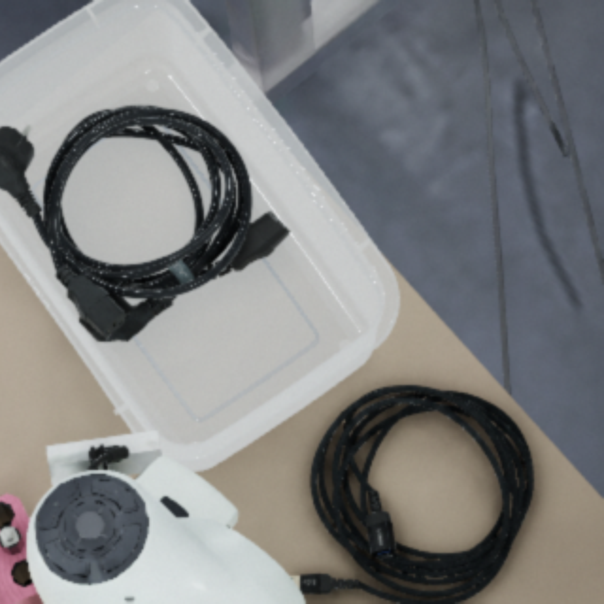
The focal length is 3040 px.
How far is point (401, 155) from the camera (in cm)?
319.8
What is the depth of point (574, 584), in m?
2.169
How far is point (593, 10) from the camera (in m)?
3.225
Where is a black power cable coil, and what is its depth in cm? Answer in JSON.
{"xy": [2, 157], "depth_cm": 222.3}
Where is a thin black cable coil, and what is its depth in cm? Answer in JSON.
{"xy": [520, 497], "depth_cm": 218.1}
